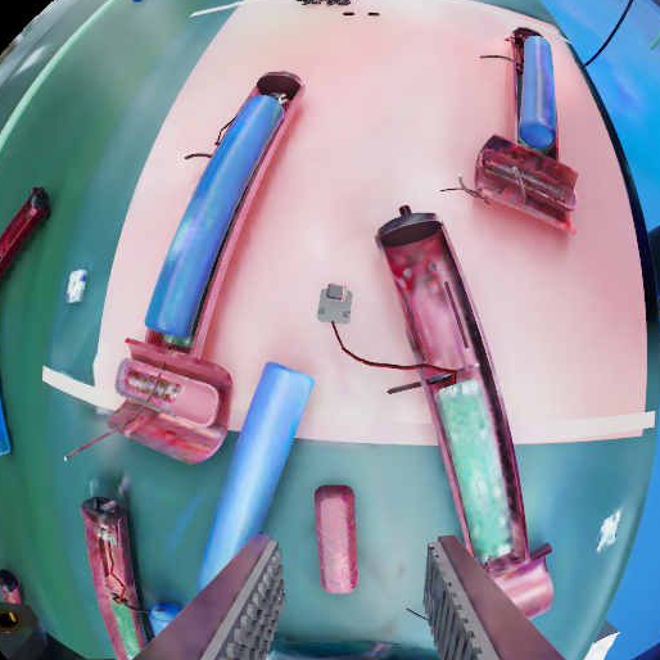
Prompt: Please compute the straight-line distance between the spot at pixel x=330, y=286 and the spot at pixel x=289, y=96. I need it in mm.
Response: I get 145 millimetres.

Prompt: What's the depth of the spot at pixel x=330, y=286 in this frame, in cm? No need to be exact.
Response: The depth is 16 centimetres.

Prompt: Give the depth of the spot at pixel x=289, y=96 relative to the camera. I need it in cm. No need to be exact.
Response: Close to 18 centimetres.

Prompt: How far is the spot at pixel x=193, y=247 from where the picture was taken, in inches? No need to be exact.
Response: Looks like 5 inches.

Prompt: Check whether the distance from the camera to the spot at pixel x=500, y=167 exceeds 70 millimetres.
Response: yes

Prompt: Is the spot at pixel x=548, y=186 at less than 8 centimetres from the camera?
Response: no

